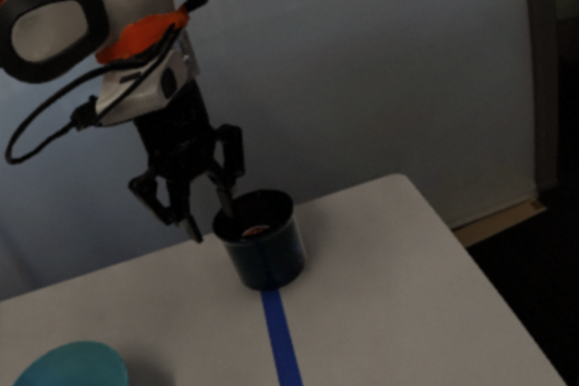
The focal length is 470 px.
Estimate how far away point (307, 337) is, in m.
0.508
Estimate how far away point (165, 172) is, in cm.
46.5
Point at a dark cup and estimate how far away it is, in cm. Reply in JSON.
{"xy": [258, 259], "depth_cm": 55.0}
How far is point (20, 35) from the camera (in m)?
0.323
